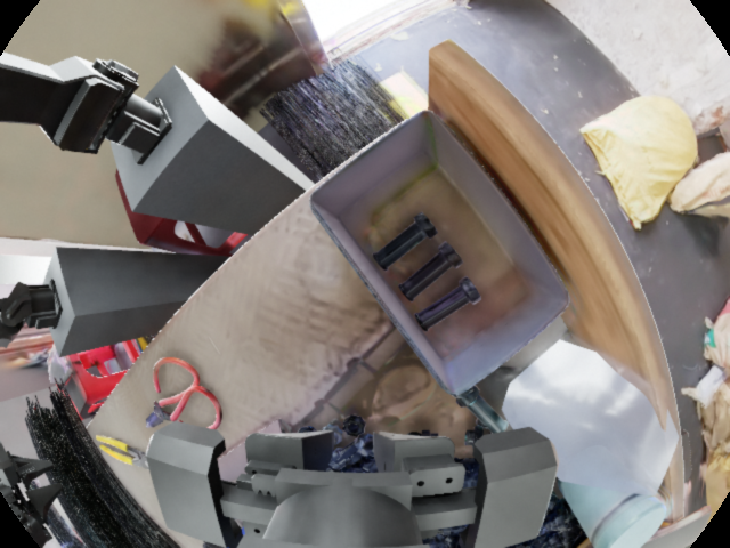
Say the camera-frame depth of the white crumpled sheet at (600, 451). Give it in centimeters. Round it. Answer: 13
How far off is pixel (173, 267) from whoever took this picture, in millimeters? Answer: 593
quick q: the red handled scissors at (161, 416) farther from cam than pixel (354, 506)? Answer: yep
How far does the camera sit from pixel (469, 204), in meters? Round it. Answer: 0.20
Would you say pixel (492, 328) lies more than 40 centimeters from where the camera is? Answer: nope
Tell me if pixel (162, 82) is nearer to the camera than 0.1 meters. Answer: nope
